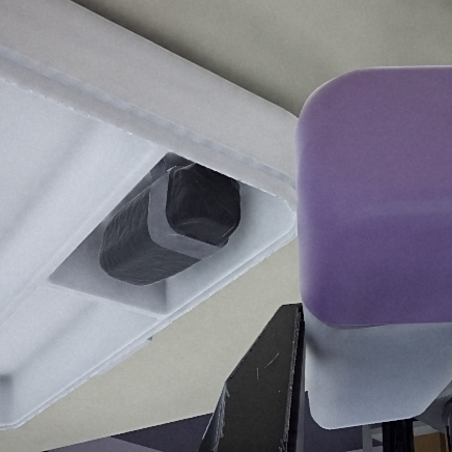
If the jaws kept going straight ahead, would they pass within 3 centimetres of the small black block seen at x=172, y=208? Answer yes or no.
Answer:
no
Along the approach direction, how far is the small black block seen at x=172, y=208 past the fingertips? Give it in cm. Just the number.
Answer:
3.8
